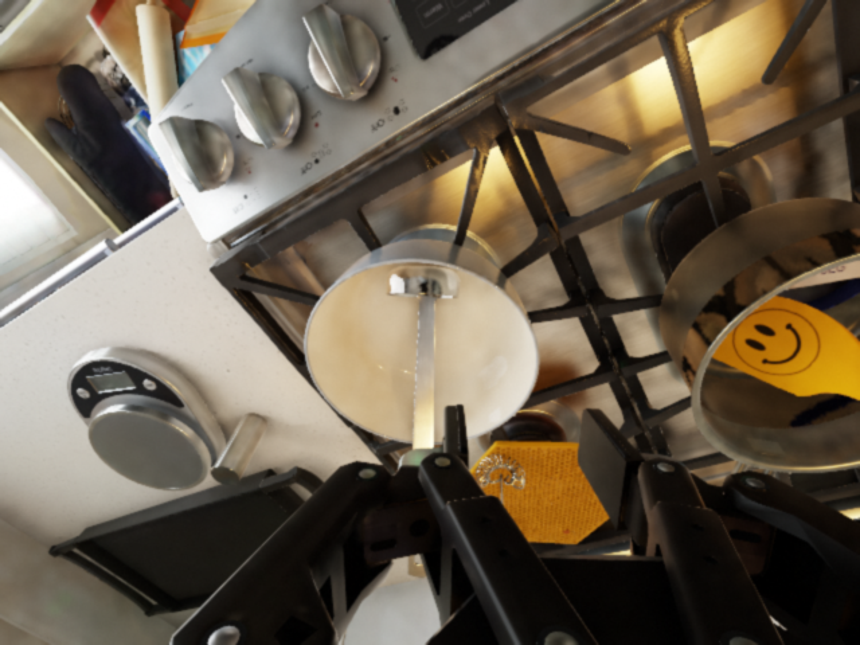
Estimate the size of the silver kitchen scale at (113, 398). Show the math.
True size ~ 20.6 cm
Opposite edges: (99, 348), (188, 489)
Size in the image = sqrt((188 - 99)**2 + (489 - 348)**2) = 167 px
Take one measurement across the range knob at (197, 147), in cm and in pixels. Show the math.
True size ~ 4.6 cm
Opposite edges: (172, 162), (225, 133)
Size in the image = sqrt((225 - 172)**2 + (162 - 133)**2) = 60 px
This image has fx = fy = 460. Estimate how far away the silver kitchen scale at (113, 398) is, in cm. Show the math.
Distance = focal length * true size / size in the image = 460 * 20.6 / 167 = 56.7 cm
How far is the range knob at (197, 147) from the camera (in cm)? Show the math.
Distance = focal length * true size / size in the image = 460 * 4.6 / 60 = 35.3 cm
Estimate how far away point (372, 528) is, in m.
0.108
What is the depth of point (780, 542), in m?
0.112
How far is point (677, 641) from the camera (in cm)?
7.2
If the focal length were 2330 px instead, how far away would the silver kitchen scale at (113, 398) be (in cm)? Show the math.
Distance = focal length * true size / size in the image = 2330 * 20.6 / 167 = 287.4 cm
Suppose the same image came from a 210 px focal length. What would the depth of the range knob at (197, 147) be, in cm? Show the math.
Distance = focal length * true size / size in the image = 210 * 4.6 / 60 = 16.1 cm
